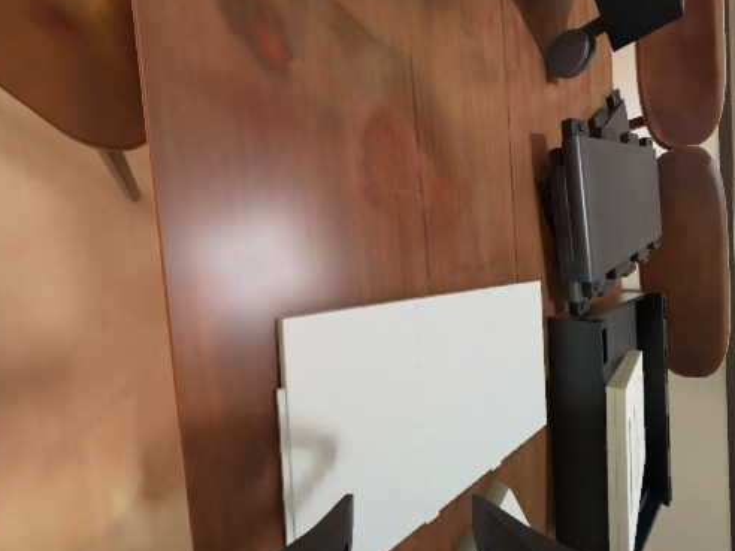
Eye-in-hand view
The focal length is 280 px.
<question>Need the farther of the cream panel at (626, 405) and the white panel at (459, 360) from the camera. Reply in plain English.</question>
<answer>Of the cream panel at (626, 405) and the white panel at (459, 360), the camera is farther from the cream panel.</answer>
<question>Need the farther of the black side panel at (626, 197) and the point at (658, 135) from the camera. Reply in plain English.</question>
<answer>Of the black side panel at (626, 197) and the point at (658, 135), the camera is farther from the point at (658, 135).</answer>
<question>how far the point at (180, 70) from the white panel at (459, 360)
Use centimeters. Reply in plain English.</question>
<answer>Going straight from the point at (180, 70) to the white panel at (459, 360) covers 25.0 cm.</answer>
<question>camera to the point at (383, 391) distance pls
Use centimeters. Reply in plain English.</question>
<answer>The z-distance from the camera to the point at (383, 391) is 18.7 cm.</answer>
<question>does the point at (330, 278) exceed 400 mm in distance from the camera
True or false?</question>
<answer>false</answer>
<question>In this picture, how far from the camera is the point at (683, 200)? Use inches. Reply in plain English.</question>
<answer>The camera is separated from the point at (683, 200) by 20.0 in.</answer>
